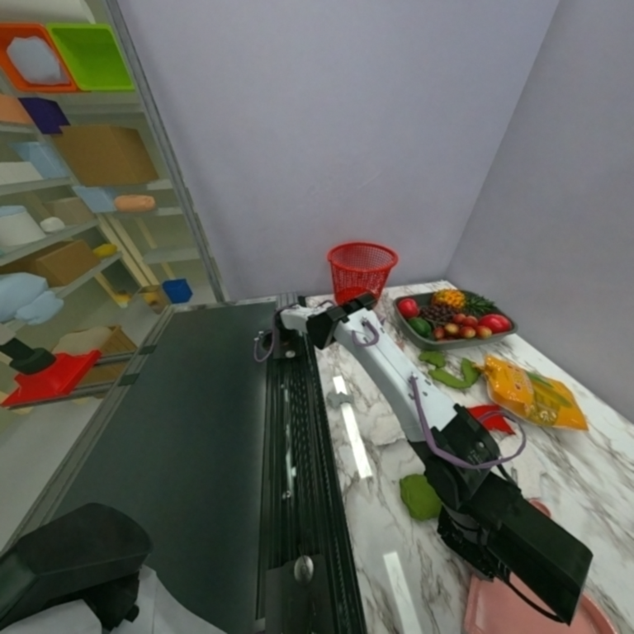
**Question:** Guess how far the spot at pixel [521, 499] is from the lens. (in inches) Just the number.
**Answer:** 8.2

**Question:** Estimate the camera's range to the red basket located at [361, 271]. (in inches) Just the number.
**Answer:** 24.6

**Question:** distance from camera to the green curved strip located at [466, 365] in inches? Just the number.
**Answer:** 23.0

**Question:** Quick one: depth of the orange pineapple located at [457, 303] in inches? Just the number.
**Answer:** 27.8

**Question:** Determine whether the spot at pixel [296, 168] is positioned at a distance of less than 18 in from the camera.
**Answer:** No.

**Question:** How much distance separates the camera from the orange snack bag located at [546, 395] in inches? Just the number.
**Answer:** 17.7

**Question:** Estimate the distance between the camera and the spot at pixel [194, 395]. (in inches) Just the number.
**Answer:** 22.1

